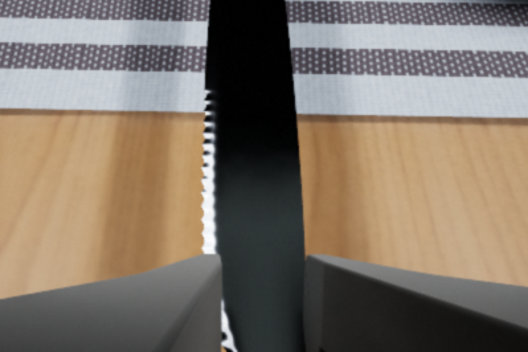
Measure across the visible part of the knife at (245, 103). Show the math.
Actual span ≈ 1.5 cm
Opposite edges: (206, 105), (294, 101)
Span in pixels = sqrt((294 - 206)^2 + (105 - 101)^2) = 88 px
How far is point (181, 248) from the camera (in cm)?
18.6
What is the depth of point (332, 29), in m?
0.24
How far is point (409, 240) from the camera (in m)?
0.19
